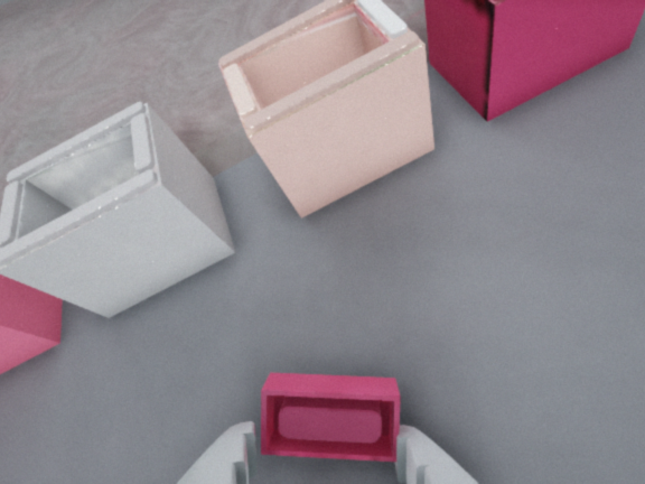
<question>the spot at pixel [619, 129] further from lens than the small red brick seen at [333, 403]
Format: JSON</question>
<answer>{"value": true}</answer>
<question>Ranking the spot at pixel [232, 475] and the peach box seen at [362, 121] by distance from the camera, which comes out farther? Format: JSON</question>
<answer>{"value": "peach box seen at [362, 121]"}</answer>
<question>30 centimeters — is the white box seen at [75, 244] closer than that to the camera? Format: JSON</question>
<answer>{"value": true}</answer>
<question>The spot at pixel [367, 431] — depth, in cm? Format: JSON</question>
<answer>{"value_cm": 9}</answer>
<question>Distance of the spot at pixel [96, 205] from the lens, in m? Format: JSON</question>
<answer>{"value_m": 0.12}</answer>
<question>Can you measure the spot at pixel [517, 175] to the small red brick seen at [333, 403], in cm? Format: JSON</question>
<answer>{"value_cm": 10}</answer>
